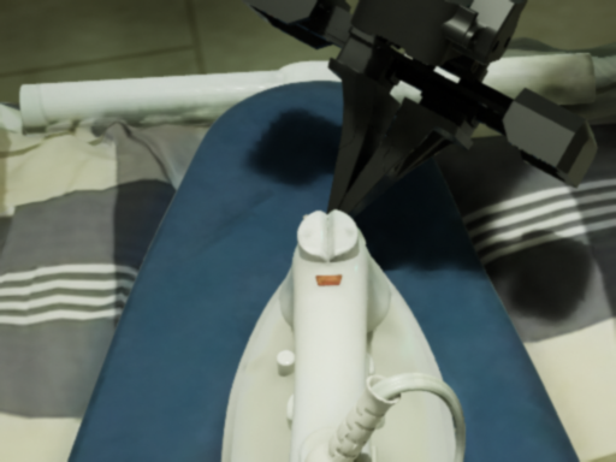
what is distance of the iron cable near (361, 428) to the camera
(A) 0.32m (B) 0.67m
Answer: (B)
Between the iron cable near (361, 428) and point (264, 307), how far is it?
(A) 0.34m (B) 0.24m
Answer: (B)
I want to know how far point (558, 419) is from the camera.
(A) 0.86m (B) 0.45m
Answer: (A)
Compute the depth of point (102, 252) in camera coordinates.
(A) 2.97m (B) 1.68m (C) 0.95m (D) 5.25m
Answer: (C)
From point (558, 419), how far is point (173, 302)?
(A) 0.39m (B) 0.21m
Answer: (B)
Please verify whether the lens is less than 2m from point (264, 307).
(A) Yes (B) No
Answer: (A)
